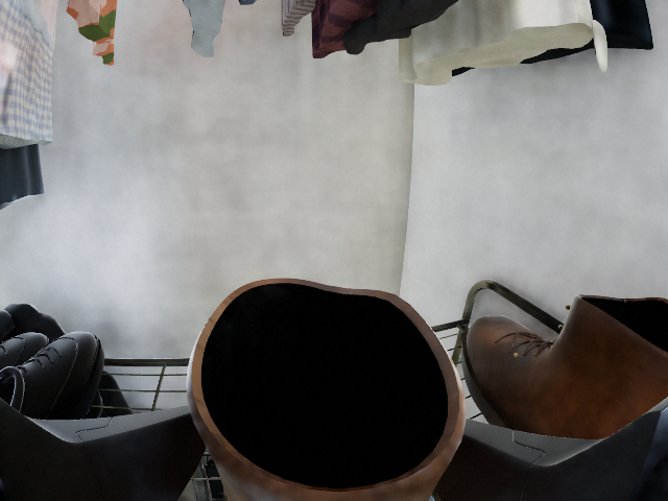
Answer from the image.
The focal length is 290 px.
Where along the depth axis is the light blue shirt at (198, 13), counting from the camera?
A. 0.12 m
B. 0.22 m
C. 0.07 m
B.
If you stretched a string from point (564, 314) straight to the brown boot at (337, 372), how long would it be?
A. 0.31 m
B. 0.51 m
A.
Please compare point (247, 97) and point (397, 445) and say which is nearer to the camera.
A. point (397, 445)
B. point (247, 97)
A.
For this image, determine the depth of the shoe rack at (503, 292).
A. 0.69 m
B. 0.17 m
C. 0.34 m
C.
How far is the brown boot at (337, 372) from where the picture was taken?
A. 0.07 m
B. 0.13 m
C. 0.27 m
B.
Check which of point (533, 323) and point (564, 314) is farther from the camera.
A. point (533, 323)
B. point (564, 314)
A.
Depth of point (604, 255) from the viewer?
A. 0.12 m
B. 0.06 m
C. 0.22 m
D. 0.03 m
C.
